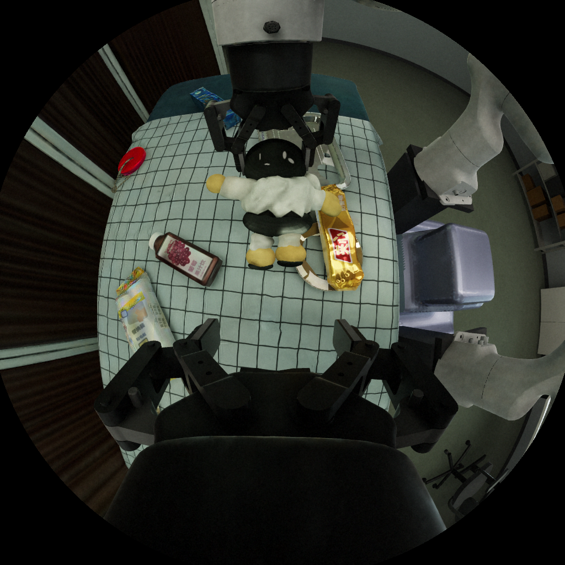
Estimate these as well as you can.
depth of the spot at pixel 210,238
Approx. 373mm.
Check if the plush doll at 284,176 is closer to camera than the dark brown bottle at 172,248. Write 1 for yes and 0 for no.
1
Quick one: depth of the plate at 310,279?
Approx. 361mm.
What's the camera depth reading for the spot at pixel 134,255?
Approx. 366mm.
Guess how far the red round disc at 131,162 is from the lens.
Approx. 373mm.
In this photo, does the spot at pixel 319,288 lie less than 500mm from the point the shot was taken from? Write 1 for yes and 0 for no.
1
